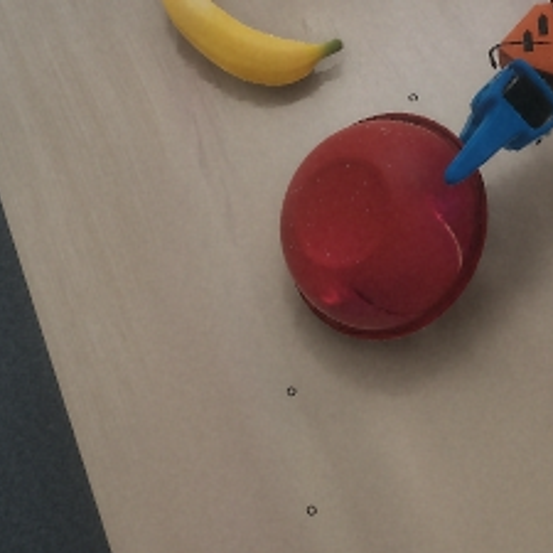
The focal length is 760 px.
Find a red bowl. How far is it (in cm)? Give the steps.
Location: (387, 251)
Endpoints: (338, 130), (434, 321)
Apparent span = √((434 − 338)² + (321 − 130)²) = 214 px
Real span ≈ 14.7 cm
Depth = focal length × real span ÷ apparent span = 760 × 14.7 ÷ 214 = 52.2 cm
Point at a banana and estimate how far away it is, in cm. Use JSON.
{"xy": [227, 43], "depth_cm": 61.8}
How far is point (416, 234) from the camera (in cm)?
48.5
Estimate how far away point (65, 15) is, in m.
0.696
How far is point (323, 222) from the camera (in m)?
0.514
